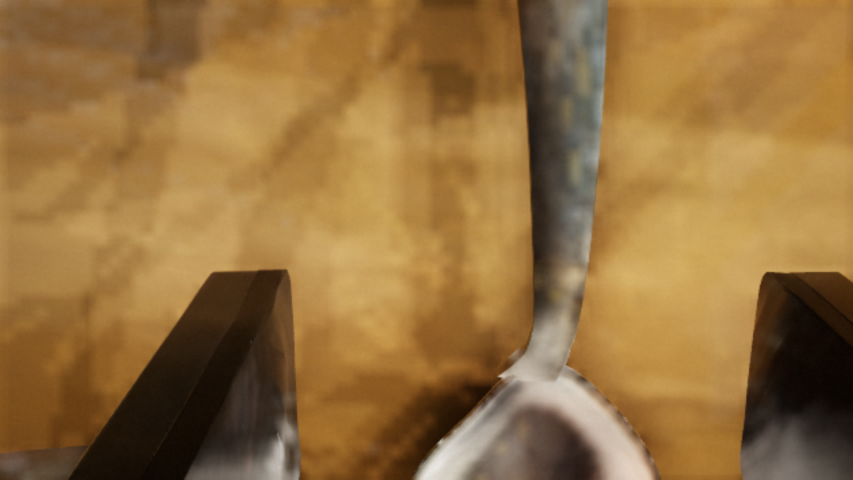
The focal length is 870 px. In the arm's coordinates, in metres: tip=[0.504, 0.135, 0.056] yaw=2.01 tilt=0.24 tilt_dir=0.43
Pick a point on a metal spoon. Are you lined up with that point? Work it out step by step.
Metal spoon: at (535, 414)
Where the gripper would land: (498, 212)
Error right in the image: about 0.006 m
Error up in the image: about -0.032 m
Image right, in the arm's axes = (cos(yaw), sin(yaw)) = (cos(2.01), sin(2.01)) = (-0.425, 0.905)
Image up, in the arm's axes = (-sin(yaw), cos(yaw)) = (-0.905, -0.425)
Move = error right * image right + error up * image up = 0.006 * (-0.425, 0.905) + (-0.032) * (-0.905, -0.425) = (0.026, 0.019) m
Goal = tip + move = (0.504, 0.135) + (0.026, 0.019) = (0.530, 0.154) m
Length of the move = sqrt(0.026^2 + 0.019^2) = 0.032 m
Lined up (within 0.02 m)? 0.032 >= 0.02, so no
